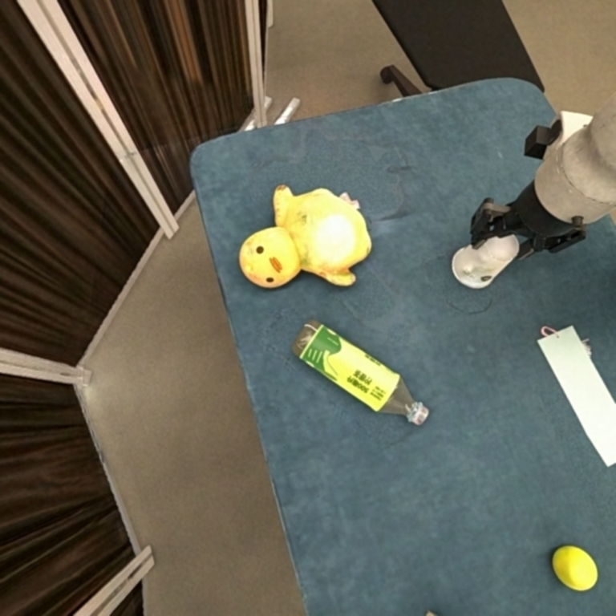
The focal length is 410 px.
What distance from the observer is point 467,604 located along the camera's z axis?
561 mm

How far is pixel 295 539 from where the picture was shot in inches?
22.40

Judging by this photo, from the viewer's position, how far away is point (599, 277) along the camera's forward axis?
0.71m

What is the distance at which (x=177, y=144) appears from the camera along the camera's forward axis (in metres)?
1.20

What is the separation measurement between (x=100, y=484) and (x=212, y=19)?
1255 millimetres

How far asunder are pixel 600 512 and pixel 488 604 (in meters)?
0.22

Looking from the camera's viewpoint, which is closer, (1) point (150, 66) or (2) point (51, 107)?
(2) point (51, 107)

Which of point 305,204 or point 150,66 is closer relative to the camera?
point 305,204

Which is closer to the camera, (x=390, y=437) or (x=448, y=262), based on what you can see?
(x=390, y=437)

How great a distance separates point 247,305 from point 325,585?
0.41 meters

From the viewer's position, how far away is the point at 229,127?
55.63 inches

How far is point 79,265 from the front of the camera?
104.0 cm

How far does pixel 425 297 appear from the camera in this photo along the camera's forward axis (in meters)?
0.68

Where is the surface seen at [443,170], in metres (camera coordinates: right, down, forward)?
(0.247, -0.252, 0.743)

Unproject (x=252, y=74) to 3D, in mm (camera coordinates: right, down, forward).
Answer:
(-184, -769, 1339)

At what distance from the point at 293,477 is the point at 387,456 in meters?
0.14

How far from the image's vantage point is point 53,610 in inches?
28.67
